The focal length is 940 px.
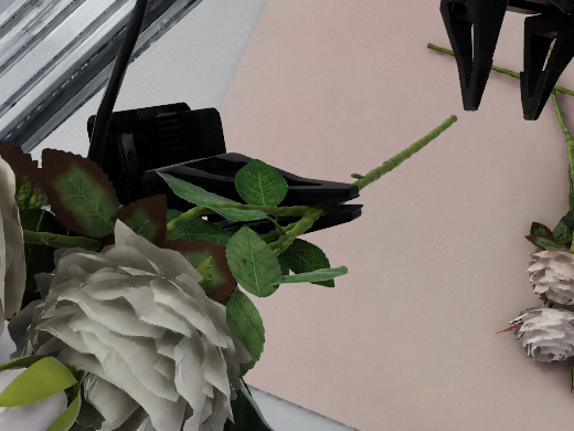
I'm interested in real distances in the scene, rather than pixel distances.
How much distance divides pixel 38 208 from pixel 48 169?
1.5cm

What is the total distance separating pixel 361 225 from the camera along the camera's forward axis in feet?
2.927

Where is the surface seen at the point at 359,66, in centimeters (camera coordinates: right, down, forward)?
(7.1, -14.4, 93.2)

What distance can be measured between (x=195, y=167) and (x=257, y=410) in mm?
160

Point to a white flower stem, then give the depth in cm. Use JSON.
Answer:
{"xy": [146, 287], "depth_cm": 24.6}

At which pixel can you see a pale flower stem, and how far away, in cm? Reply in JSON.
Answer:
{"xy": [541, 335], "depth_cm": 80.5}

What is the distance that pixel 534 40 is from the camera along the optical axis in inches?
26.10

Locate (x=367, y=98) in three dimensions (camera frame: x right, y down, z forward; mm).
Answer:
(78, -112, 923)

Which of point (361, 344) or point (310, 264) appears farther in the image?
point (361, 344)

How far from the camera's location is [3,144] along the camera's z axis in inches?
11.47

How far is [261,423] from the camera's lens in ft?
0.938

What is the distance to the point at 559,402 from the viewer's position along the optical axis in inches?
33.03

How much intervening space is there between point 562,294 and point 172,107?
48.2cm

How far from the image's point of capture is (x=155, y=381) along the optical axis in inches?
9.48

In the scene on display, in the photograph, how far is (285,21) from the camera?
94.8 centimetres

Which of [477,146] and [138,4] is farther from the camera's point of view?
[477,146]

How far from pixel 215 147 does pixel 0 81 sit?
565 mm

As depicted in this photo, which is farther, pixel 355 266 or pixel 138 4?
pixel 355 266

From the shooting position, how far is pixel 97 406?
244 mm
